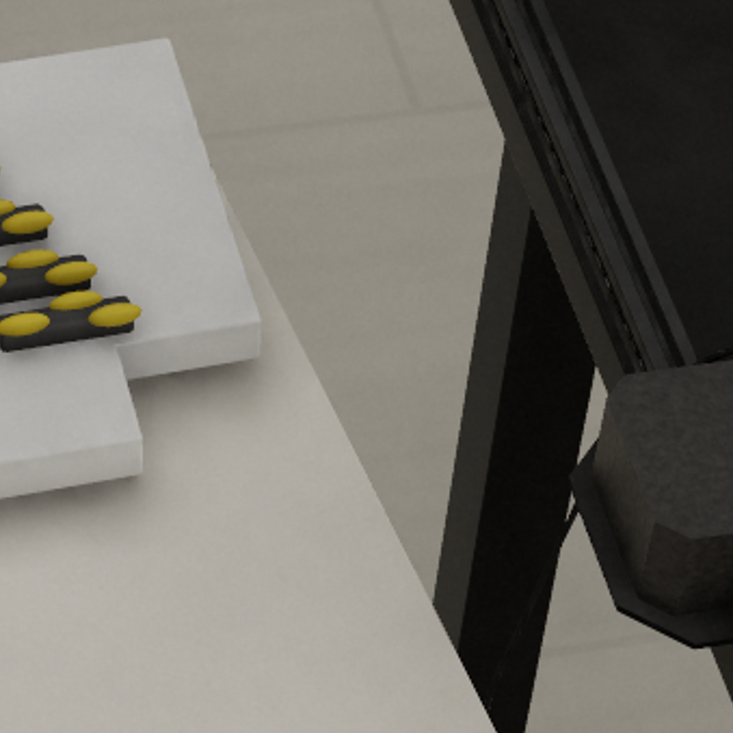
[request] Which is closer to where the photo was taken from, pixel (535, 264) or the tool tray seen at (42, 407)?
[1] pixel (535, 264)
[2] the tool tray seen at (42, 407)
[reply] 2
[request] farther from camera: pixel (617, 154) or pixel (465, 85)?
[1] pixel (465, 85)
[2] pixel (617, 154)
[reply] 1
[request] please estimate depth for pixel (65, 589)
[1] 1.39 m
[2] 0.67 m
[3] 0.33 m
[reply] 1
